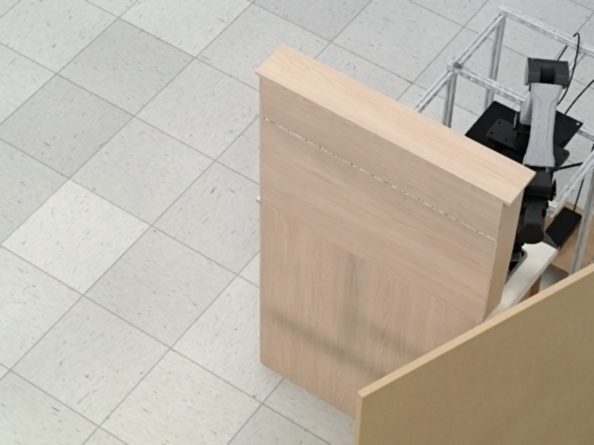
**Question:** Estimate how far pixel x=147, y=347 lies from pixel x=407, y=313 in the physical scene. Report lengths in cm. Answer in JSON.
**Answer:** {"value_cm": 92}

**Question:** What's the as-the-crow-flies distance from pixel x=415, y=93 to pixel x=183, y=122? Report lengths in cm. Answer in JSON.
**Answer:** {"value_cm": 72}

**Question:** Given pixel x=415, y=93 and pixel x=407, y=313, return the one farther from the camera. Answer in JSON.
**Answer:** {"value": "pixel x=415, y=93"}

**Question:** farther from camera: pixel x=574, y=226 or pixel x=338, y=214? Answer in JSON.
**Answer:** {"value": "pixel x=574, y=226"}

